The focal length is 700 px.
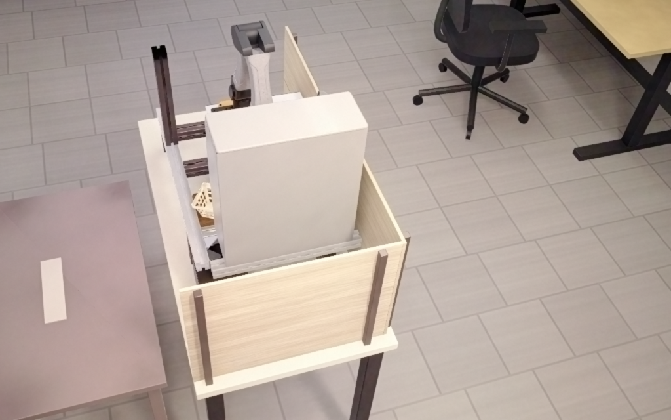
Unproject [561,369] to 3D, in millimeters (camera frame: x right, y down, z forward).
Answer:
(918, 644, 2855)

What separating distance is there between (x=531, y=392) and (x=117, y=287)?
1650 millimetres

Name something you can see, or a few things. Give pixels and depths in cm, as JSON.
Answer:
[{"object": "cream plastic basket", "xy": [210, 214], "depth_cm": 212.8}, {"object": "washing machine", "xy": [281, 171], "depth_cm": 174.6}]

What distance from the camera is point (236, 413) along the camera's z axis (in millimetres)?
2629

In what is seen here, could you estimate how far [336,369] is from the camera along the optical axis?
9.134 feet

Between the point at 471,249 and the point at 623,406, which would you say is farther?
the point at 471,249

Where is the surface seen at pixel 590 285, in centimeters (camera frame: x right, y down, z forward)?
(114.3, 33.9, 315.5)

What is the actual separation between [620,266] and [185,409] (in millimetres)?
2031

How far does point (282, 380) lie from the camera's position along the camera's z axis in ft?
8.966

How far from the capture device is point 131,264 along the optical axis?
2145 mm

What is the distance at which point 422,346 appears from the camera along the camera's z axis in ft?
9.451

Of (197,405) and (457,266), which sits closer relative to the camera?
(197,405)

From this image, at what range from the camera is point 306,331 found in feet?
6.208

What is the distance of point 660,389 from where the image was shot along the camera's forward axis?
2824mm

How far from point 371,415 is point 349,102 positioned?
137.3 cm

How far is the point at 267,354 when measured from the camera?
1.911 meters

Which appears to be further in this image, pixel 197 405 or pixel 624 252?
pixel 624 252

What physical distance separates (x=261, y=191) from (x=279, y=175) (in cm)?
6.4
